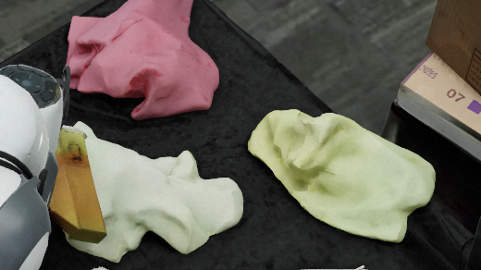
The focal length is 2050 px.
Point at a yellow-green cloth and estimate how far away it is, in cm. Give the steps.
Location: (374, 192)
Endpoints: (256, 127), (413, 210)
Size in the image = √((413 − 256)² + (210 − 127)²) = 178 px
Actual size ≈ 21.0 cm
Depth = focal length × actual size / size in the image = 2050 × 21.0 / 178 = 241.9 cm
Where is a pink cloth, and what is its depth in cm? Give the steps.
Location: (133, 42)
Endpoints: (120, 7), (156, 117)
Size in the image = √((156 − 120)² + (117 − 7)²) = 116 px
Actual size ≈ 14.4 cm
Depth = focal length × actual size / size in the image = 2050 × 14.4 / 116 = 254.5 cm
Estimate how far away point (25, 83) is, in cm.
203.1
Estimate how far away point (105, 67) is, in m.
2.422
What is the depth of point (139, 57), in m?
2.414
